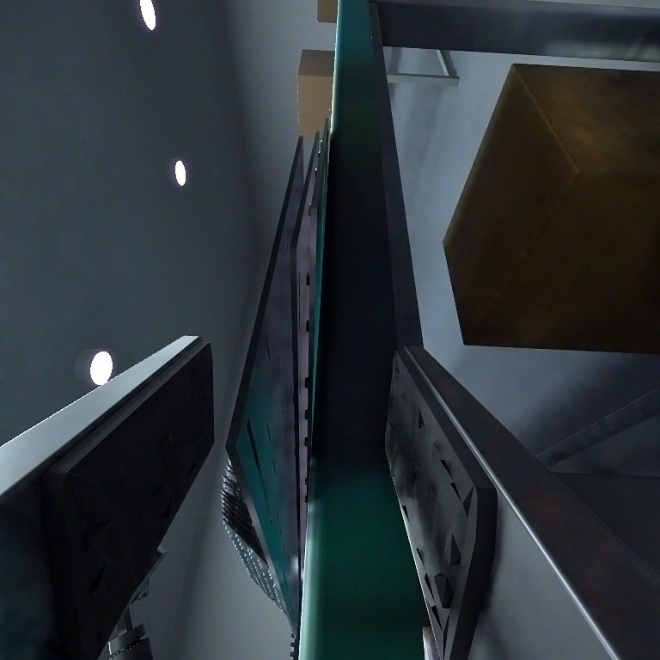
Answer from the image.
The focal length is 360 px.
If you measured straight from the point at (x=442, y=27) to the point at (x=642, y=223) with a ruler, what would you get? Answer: 40.3 cm.
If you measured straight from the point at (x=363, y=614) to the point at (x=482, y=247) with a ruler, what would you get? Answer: 67.2 cm.
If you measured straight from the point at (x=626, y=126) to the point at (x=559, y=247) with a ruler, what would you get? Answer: 16.8 cm.
